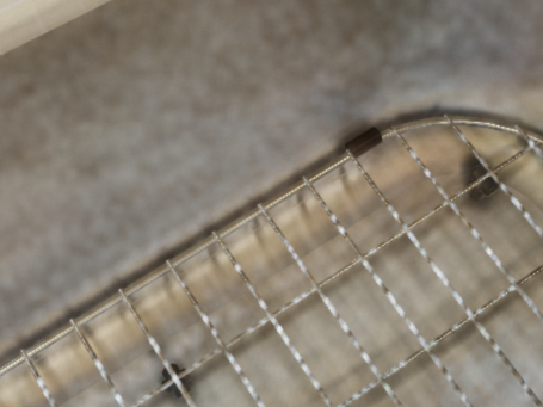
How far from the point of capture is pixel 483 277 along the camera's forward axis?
1.580ft

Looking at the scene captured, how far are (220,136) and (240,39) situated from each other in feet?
0.19

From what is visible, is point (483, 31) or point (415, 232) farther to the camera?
point (415, 232)

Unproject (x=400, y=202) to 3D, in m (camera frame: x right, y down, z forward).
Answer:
(0.069, -0.001, 0.496)

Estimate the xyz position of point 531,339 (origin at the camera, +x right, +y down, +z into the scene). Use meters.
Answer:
(0.132, 0.069, 0.469)

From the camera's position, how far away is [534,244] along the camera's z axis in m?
0.49

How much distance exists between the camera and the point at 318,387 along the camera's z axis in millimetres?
427

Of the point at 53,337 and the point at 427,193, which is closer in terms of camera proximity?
the point at 53,337

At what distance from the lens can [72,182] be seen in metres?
0.37

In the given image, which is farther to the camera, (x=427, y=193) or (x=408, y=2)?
(x=427, y=193)

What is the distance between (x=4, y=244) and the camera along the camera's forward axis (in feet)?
1.23

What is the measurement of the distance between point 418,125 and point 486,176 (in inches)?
1.71

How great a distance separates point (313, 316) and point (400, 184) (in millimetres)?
88

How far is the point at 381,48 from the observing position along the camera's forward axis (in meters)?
0.44

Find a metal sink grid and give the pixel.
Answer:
[176, 377]

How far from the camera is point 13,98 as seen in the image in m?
0.31

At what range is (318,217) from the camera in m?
0.49

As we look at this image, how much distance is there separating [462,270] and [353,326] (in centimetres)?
6.5
